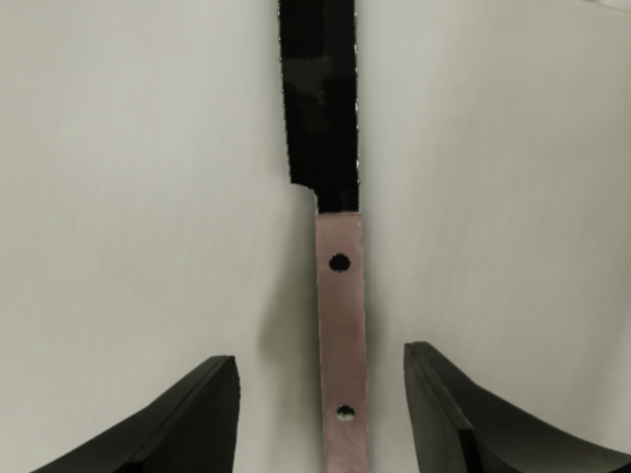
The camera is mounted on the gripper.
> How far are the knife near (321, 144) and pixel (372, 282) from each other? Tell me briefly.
4.1 centimeters
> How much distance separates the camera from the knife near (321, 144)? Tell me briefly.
14.8 centimeters or so.
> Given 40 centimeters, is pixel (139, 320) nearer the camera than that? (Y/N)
Y
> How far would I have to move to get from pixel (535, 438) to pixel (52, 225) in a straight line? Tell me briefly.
Estimated: 13.2 centimeters.
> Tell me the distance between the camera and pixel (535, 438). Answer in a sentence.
The depth is 7.9 centimeters.
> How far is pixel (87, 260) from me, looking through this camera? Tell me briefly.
16.5 centimeters.
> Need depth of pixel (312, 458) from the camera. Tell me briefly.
18.4 centimeters or so.
